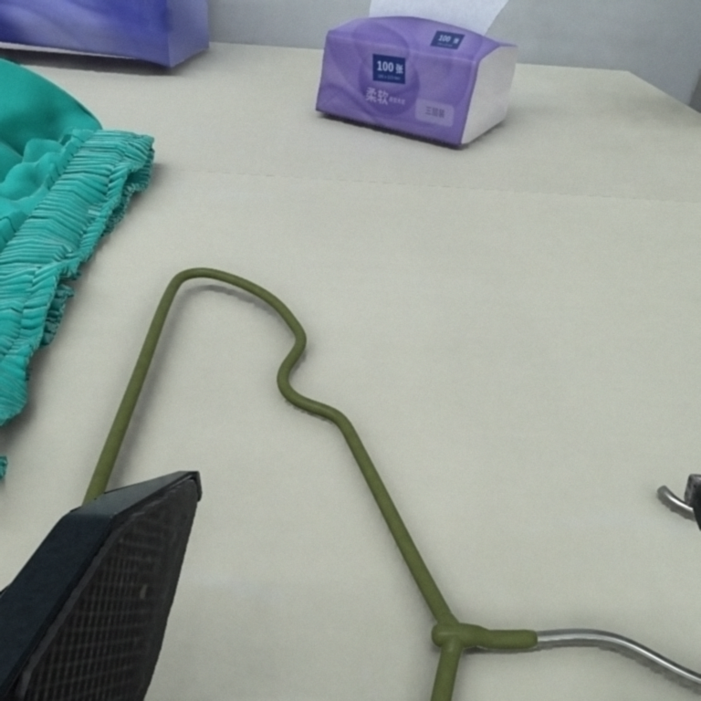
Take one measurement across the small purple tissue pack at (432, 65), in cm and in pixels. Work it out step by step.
Real size ≈ 14.0 cm
Opposite edges: (324, 49), (512, 77)
Size in pixels = √((512 - 324)² + (77 - 49)²) = 190 px
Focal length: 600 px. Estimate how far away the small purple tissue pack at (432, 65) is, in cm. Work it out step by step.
Depth = focal length × real size / size in pixels = 600 × 14.0 / 190 = 44.2 cm
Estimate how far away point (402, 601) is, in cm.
14.0
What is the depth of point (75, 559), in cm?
6.9
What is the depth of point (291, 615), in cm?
13.6
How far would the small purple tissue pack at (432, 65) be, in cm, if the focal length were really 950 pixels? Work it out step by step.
Depth = focal length × real size / size in pixels = 950 × 14.0 / 190 = 70.0 cm
